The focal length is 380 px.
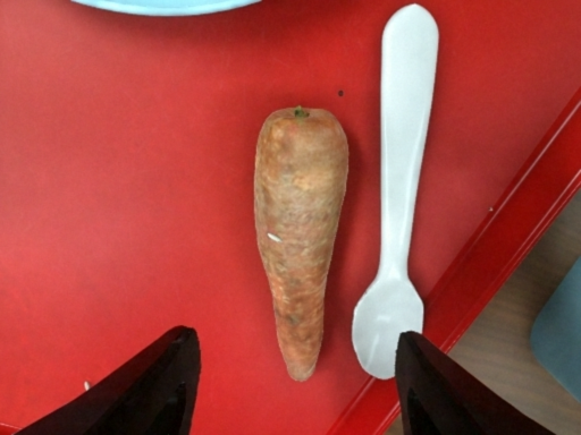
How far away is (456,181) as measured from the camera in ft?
0.533

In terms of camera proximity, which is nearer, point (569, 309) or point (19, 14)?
point (19, 14)

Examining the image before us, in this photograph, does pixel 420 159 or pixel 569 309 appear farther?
pixel 569 309

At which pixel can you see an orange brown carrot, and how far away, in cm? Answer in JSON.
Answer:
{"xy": [300, 241], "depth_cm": 13.3}

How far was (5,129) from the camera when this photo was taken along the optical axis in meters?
0.142

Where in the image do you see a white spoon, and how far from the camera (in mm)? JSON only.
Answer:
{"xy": [407, 128], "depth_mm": 143}

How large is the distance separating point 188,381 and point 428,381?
0.168 feet

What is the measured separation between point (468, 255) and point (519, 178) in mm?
40

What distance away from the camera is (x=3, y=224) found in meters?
0.156

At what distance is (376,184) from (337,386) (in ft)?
0.371

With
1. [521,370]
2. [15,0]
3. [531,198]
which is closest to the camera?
[15,0]

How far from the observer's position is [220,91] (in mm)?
142

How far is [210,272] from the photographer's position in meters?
0.171

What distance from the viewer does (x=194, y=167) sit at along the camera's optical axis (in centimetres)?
15.2

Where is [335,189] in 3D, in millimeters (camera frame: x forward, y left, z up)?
(128, -15, 9)

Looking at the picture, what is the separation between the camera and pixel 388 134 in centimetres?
14.4

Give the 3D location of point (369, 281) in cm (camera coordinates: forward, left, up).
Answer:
(17.9, -3.7, -3.0)

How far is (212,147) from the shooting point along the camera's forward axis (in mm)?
150

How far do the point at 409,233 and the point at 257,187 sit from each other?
0.068m
